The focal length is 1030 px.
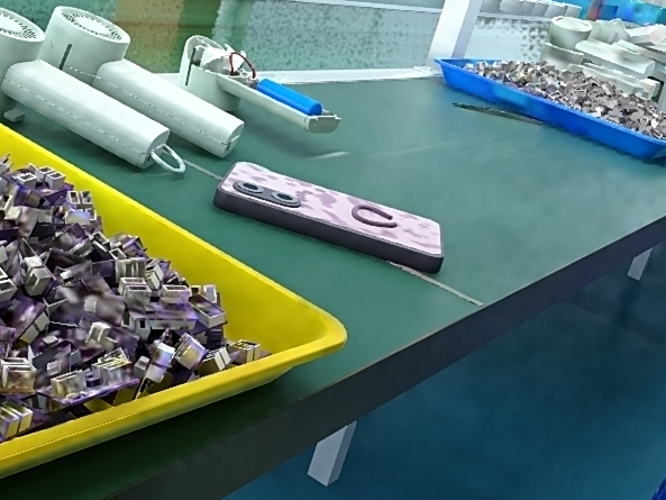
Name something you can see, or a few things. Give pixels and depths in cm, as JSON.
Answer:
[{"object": "phone", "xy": [302, 212], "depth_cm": 68.0}, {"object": "blue parts tray", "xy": [559, 90], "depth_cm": 139.2}]

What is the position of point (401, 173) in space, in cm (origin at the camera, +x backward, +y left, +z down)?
(-90.8, -5.9, -6.7)

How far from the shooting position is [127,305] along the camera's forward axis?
41.6cm

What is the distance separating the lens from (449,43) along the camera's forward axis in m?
1.493

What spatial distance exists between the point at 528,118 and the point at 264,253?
2.531 ft

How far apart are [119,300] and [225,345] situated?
0.066m

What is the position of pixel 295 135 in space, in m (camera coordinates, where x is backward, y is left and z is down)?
(-0.929, 0.034, -0.104)

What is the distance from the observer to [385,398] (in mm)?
568

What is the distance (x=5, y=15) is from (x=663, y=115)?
3.178 ft

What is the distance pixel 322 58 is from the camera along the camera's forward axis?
1362 mm

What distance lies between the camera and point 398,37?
5.849ft

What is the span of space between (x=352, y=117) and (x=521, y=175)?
17.9 centimetres

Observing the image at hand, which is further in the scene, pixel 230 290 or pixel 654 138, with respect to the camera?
pixel 654 138

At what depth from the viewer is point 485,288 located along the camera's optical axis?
0.690 m

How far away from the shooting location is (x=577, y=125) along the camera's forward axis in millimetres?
1341

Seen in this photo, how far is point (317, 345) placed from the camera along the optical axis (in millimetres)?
457

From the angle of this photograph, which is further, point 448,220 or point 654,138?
point 654,138

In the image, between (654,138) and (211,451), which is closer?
(211,451)
